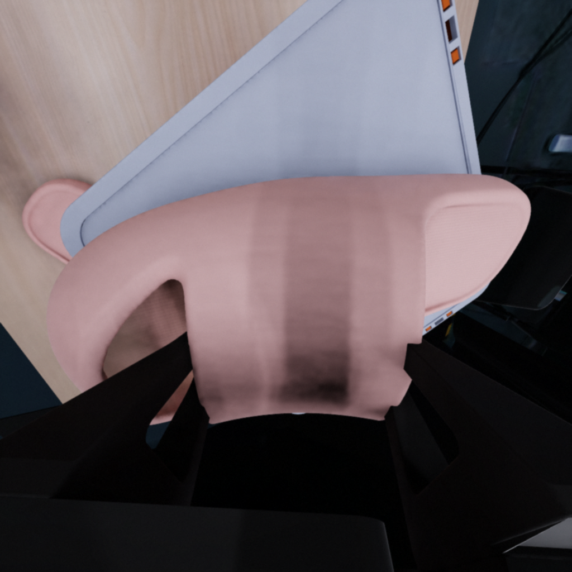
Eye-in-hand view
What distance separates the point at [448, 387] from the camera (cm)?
6 cm
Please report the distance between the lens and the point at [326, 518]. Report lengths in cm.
4 cm
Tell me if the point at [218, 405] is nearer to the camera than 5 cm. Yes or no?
no
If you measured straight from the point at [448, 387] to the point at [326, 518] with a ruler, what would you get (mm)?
40 mm
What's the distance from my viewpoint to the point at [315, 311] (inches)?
3 in
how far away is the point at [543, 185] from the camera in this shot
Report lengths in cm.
87 cm
